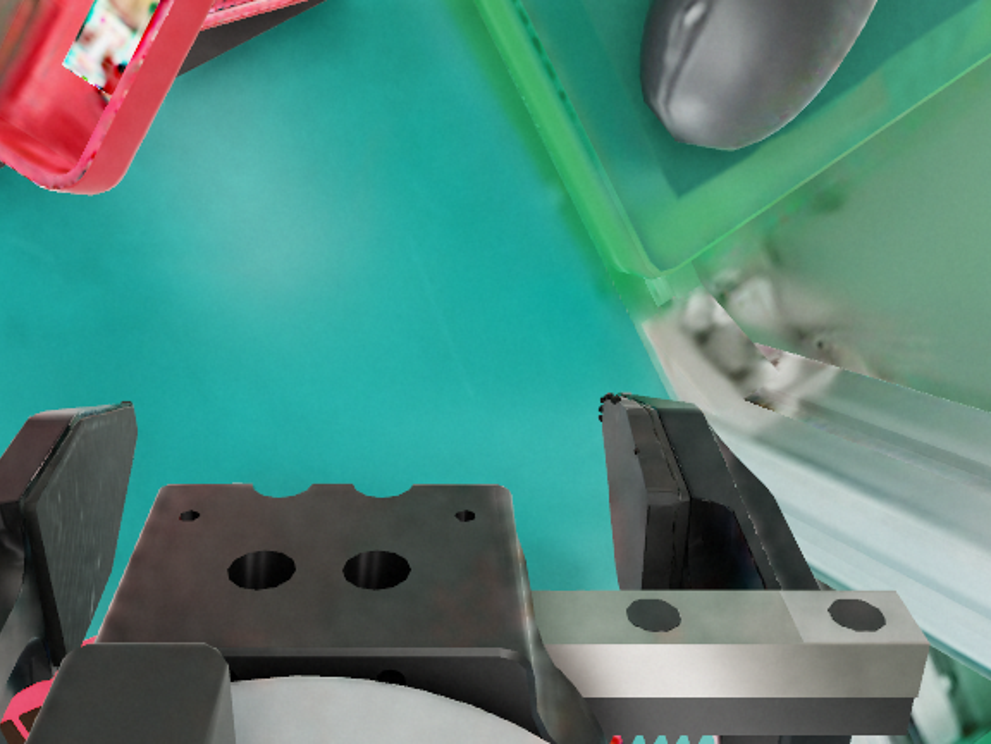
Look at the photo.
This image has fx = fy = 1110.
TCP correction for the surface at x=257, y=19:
3.5 cm left / 4.9 cm up
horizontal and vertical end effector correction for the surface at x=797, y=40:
10.4 cm right / 4.5 cm up
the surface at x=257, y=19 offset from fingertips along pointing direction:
13.1 cm
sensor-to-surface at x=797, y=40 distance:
28.4 cm
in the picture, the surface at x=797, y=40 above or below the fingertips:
above
